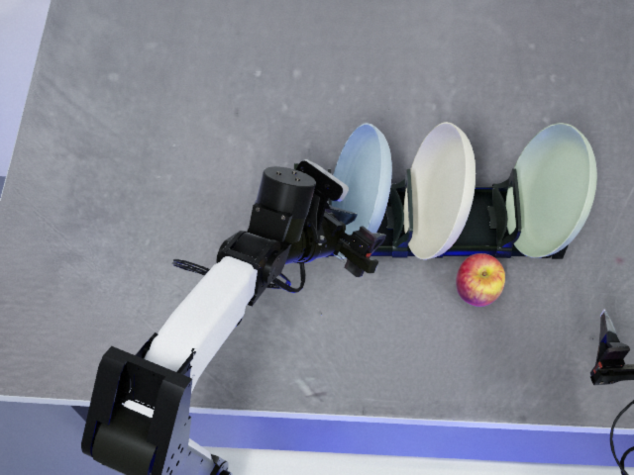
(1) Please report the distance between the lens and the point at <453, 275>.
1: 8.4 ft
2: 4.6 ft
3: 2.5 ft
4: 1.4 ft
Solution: 2: 4.6 ft
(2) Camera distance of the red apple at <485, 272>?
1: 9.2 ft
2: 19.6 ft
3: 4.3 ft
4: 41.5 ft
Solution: 3: 4.3 ft
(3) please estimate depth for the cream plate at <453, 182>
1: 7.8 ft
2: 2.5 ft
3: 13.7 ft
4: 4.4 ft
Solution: 4: 4.4 ft
